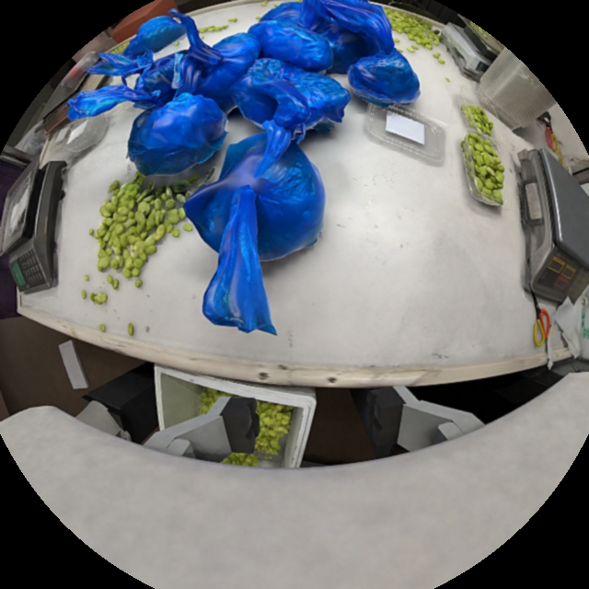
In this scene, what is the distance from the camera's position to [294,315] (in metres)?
0.340

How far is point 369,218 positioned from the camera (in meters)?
0.326

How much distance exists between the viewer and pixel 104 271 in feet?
1.159

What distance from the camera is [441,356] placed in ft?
1.092

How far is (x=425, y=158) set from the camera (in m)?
0.313

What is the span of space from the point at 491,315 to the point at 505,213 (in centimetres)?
22.4

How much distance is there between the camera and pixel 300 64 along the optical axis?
0.759 ft

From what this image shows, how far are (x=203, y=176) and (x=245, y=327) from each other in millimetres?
307

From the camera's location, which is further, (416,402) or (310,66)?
(310,66)

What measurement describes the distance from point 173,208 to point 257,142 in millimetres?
201

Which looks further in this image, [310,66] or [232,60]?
[310,66]

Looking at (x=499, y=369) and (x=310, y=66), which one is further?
(x=499, y=369)

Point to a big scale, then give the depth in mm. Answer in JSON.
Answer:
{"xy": [542, 237], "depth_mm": 240}

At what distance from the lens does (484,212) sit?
31.2 centimetres

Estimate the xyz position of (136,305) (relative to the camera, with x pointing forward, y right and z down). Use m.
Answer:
(0.353, -0.299, 0.020)

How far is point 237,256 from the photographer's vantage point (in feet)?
0.613

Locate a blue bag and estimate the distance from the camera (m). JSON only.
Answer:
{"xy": [243, 211], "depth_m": 0.199}

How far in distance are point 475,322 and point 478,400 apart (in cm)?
47.0

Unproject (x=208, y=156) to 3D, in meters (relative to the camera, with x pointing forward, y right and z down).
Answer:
(0.289, -0.135, -0.216)
